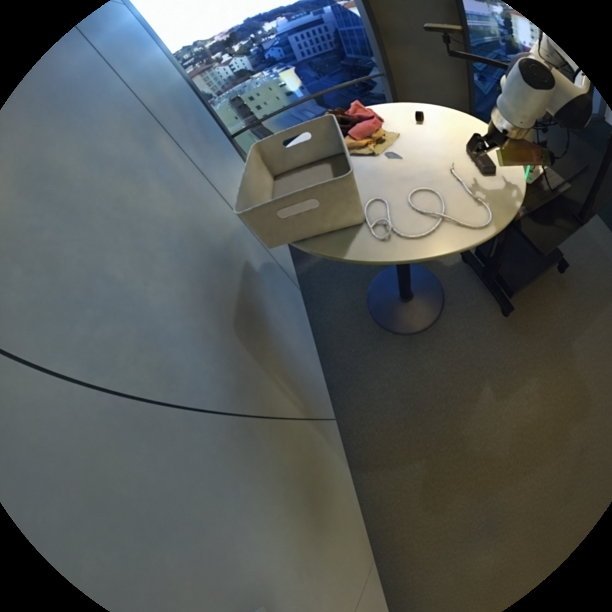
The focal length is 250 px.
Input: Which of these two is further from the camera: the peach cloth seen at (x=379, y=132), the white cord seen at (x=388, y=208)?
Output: Depth comparison of the peach cloth seen at (x=379, y=132) and the white cord seen at (x=388, y=208): the farther is the peach cloth.
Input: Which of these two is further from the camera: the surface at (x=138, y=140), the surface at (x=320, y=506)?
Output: Depth comparison of the surface at (x=138, y=140) and the surface at (x=320, y=506): the farther is the surface at (x=320, y=506).
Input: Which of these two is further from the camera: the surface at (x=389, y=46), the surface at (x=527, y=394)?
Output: Depth comparison of the surface at (x=389, y=46) and the surface at (x=527, y=394): the farther is the surface at (x=389, y=46).
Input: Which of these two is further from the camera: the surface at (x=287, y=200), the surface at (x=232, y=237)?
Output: Depth comparison of the surface at (x=287, y=200) and the surface at (x=232, y=237): the farther is the surface at (x=232, y=237).
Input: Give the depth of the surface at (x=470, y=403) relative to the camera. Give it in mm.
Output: Looking through the camera, the surface at (x=470, y=403) is about 1153 mm away.
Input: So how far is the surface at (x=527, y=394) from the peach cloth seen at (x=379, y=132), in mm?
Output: The segment joining the surface at (x=527, y=394) and the peach cloth seen at (x=379, y=132) has a length of 1575 mm.
